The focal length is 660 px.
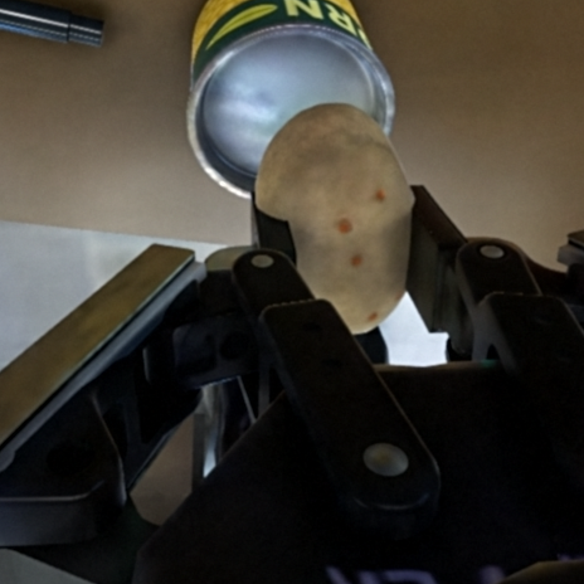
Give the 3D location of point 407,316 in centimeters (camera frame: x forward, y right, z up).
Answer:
(160.8, 26.1, -4.8)

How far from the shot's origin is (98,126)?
0.261m

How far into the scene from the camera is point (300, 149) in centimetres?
14.6

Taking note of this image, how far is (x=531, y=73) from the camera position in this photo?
0.266 m

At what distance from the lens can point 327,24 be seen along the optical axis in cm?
19.0

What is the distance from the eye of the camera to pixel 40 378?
8.9 centimetres

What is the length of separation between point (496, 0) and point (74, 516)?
0.766ft

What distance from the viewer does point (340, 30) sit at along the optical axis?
186 mm

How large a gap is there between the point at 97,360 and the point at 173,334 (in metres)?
0.024

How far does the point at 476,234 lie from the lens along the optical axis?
0.325 meters

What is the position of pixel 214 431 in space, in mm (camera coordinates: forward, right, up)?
(1868, -220, -370)

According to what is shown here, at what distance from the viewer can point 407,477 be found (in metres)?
0.076

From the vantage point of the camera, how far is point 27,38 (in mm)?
230

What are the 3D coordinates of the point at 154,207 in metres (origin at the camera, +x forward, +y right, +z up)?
(0.294, -0.063, 0.039)

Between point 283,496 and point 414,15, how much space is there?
0.688ft

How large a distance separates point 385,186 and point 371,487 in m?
0.085

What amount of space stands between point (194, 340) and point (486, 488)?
2.24 inches
